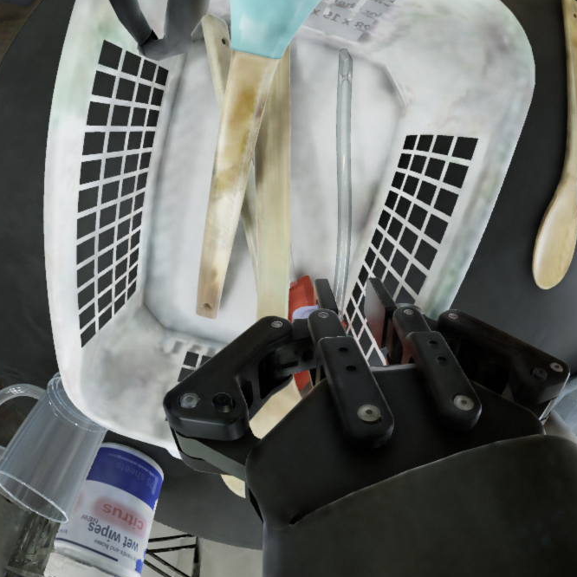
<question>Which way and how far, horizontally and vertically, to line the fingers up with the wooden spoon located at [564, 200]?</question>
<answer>To face the wooden spoon located at [564, 200] head-on, the hand should translate 230 millimeters to the right and 52 millimeters up.</answer>
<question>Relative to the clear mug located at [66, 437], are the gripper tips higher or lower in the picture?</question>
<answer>In the picture, the gripper tips appear higher than the clear mug located at [66, 437].</answer>
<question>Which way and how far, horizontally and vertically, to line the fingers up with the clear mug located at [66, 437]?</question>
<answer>To face the clear mug head-on, the hand should translate 244 millimeters to the left and 157 millimeters down.</answer>
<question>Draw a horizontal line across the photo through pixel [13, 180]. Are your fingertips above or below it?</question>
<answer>In the photo, the fingertips are below pixel [13, 180].</answer>
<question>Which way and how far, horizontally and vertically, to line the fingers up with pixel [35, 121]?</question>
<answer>To face pixel [35, 121] head-on, the hand should translate 244 millimeters to the left and 121 millimeters up.</answer>
